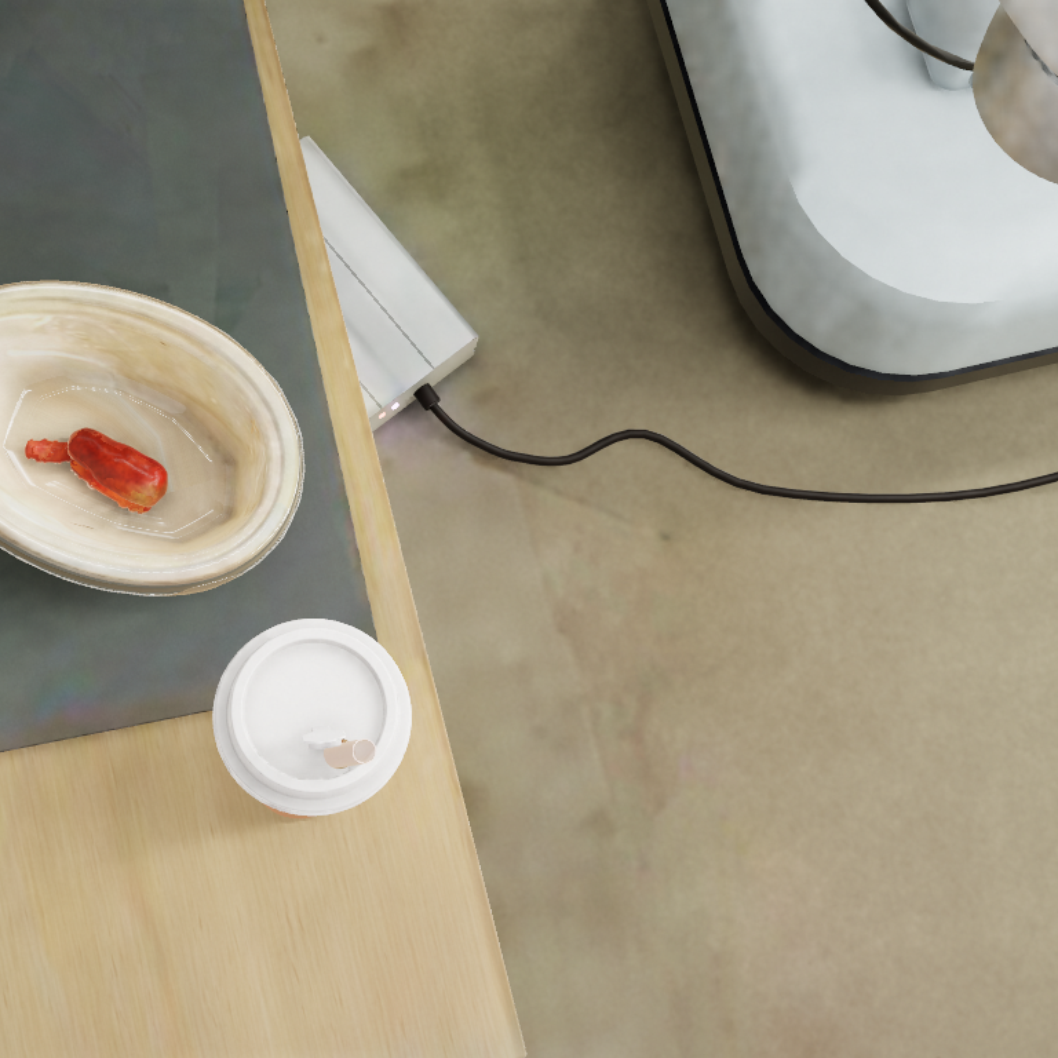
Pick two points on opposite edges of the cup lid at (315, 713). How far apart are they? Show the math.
Real size ≈ 9.2 cm
Endpoints: (242, 787), (382, 647)
Apparent size = √((382 − 242)² + (787 − 647)²) = 198 px
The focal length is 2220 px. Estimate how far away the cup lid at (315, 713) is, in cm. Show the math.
Distance from the camera = focal length × real size / apparent size = 2220 × 9.2 / 198 = 103.2 cm
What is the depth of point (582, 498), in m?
2.023
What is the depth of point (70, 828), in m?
1.185
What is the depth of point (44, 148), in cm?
127.7
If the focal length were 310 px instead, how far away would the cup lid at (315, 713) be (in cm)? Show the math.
Distance from the camera = focal length × real size / apparent size = 310 × 9.2 / 198 = 14.4 cm
